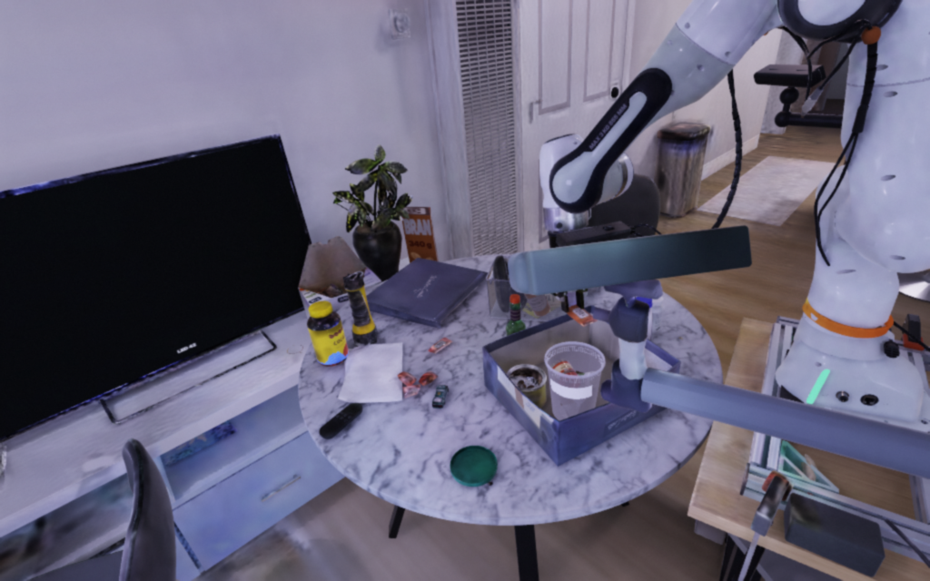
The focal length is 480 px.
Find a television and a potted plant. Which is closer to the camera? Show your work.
Television: pixel (194, 263), depth ≈ 141.7 cm
Potted plant: pixel (380, 258), depth ≈ 171.2 cm
Depths: 141.7 < 171.2
Answer: television
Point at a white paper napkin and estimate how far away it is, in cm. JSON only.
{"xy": [362, 375], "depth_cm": 118.6}
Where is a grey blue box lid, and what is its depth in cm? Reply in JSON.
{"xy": [426, 297], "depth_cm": 145.3}
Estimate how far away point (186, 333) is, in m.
1.448
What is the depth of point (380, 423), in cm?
104.4
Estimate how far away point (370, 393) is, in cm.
112.2
